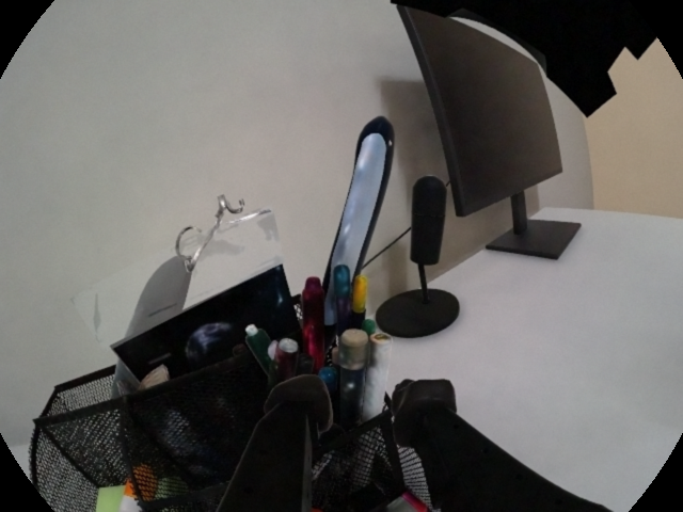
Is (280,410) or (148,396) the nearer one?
(280,410)

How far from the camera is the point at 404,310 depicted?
341 millimetres

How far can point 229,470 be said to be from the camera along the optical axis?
12.3 centimetres

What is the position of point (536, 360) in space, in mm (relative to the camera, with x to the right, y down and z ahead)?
(186, 99, 192)

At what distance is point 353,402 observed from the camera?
3.76 inches

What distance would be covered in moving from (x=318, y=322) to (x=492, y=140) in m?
0.395

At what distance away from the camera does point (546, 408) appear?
0.140 metres

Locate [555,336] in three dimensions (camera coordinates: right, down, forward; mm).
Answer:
(225, 85, 206)

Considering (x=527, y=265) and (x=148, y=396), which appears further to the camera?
(x=527, y=265)

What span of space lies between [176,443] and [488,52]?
63.7 cm

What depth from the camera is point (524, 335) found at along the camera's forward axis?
0.752ft

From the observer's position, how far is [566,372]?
6.30 inches

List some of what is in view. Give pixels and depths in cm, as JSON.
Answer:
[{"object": "white pen", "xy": [378, 387], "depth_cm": 9.4}, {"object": "tan ended pen", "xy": [350, 373], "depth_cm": 9.2}, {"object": "monitor", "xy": [505, 110], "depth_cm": 35.5}, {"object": "black mesh organizer", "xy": [203, 496], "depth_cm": 6.6}]

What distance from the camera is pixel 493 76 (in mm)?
335

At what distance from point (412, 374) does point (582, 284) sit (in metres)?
0.278

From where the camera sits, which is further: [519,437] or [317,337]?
[519,437]

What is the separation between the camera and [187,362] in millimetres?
115

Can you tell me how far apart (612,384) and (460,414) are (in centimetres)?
14.4
